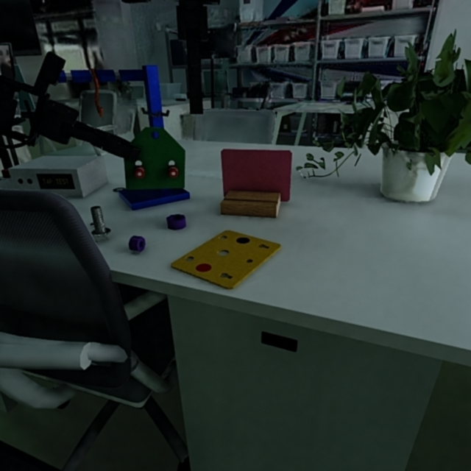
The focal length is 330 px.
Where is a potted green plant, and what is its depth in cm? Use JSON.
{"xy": [435, 133], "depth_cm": 68.1}
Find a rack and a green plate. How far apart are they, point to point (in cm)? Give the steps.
Rack: at (256, 207), depth ≈ 74.0 cm
Green plate: at (153, 148), depth ≈ 70.9 cm
Gap across the image ≈ 25.7 cm
Depth gap = 74.0 − 70.9 = 3.1 cm
Total distance = √(gap across the image² + depth gap²) = √(25.7² + 3.1²) = 25.9 cm
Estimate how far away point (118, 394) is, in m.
0.713
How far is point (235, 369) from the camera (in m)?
0.557
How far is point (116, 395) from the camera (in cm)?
71.7
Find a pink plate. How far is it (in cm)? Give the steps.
Pixel: (241, 165)
Opposite edges: (222, 173), (291, 176)
Size in the image = √((291 − 222)² + (176 − 173)²) = 69 px
True size ≈ 17.0 cm
Depth = focal length × true size / size in the image = 330 × 17.0 / 69 = 81.3 cm
